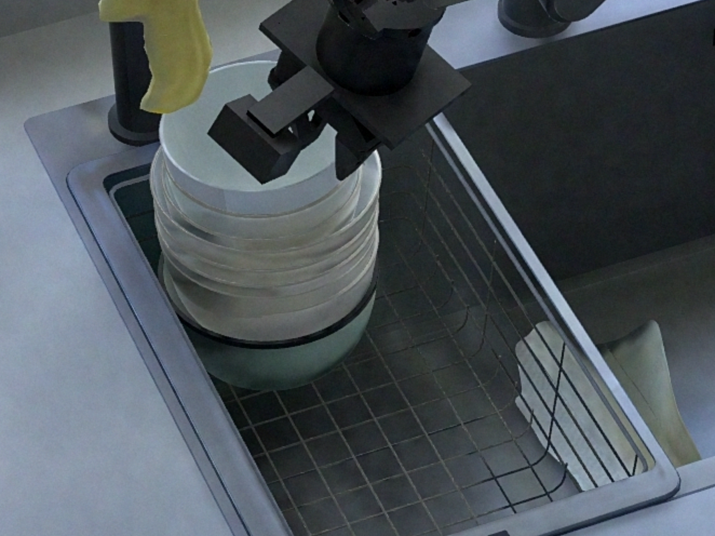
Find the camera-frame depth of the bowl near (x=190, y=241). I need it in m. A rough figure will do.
2.0 meters
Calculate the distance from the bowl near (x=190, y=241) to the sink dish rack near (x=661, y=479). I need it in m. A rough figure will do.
0.3 meters
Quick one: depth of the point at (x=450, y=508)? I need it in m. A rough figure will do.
2.2 meters
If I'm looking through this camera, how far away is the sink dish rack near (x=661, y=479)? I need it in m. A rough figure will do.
1.9 meters
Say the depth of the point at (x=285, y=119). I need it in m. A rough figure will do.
1.8 meters
